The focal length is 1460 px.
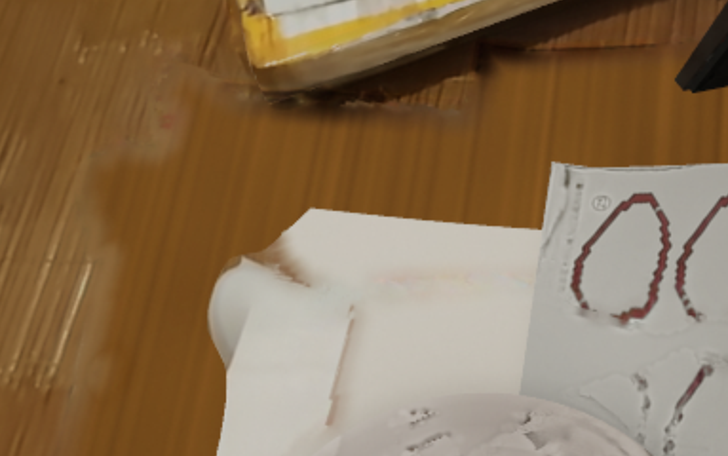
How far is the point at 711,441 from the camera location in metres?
0.517

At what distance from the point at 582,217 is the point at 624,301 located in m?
0.040

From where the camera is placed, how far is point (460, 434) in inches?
20.95

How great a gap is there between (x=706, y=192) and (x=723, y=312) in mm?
52

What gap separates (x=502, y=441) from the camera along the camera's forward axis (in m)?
0.530

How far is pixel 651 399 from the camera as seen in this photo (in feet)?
1.738

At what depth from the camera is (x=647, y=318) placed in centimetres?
54.6

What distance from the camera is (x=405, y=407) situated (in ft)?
1.740

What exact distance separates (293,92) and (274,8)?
54 mm

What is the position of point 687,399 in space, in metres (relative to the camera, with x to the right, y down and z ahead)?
(0.118, 0.063, 0.527)

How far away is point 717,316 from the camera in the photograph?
1.772 ft

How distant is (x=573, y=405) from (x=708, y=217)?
0.307ft

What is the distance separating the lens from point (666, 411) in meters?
0.526

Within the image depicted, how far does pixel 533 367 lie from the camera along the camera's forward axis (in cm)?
54.5

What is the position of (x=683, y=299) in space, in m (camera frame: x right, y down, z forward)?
(0.121, 0.027, 0.546)

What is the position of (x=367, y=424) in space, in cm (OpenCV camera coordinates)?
(0.1, 7.1, 53.0)
